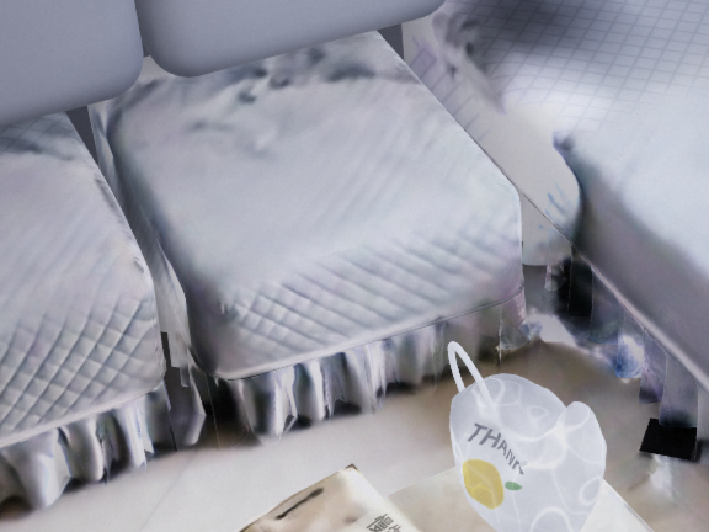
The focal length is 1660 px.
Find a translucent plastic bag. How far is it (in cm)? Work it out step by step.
Position in the image: (564, 448)
Opposite edges: (450, 436), (602, 436)
Span in the image = 602 − 450 = 152 px
True span ≈ 21.7 cm
Depth = focal length × true span / span in the image = 1660 × 21.7 / 152 = 237.0 cm
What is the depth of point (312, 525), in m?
2.28
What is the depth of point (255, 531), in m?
2.29
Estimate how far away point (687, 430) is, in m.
3.11
